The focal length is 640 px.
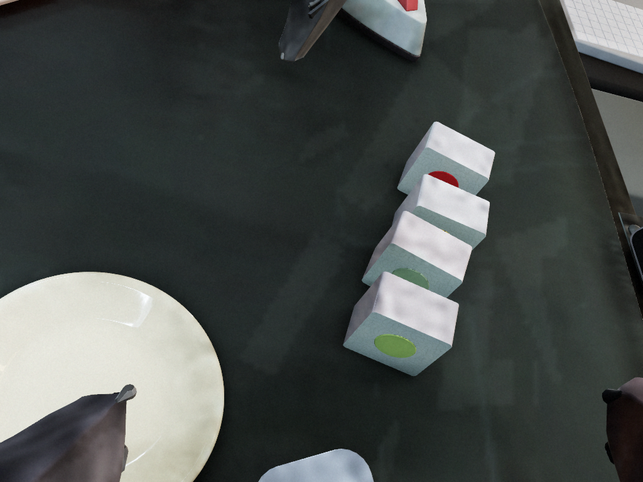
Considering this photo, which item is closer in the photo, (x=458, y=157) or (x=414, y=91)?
(x=458, y=157)

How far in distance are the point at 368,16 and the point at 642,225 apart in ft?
0.714

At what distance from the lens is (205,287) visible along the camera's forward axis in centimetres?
28.0

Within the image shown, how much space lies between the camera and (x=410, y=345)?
0.882 feet

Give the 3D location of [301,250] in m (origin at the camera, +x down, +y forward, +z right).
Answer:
(0.004, 0.308, -0.010)

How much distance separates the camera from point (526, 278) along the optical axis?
1.134 feet

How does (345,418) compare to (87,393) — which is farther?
(345,418)

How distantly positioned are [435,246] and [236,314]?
94mm

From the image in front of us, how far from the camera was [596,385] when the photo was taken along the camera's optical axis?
1.058 feet

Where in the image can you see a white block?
[409,319]

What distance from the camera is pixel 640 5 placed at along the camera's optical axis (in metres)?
1.092

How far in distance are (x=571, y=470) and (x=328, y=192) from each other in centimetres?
17.6

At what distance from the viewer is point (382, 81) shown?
1.291ft

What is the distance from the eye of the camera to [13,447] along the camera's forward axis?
0.227 ft

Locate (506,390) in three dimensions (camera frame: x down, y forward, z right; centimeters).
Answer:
(7.1, 30.3, 8.8)

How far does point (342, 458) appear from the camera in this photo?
0.205 metres

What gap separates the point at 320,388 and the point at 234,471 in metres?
0.051

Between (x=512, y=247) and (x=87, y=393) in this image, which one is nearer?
(x=87, y=393)
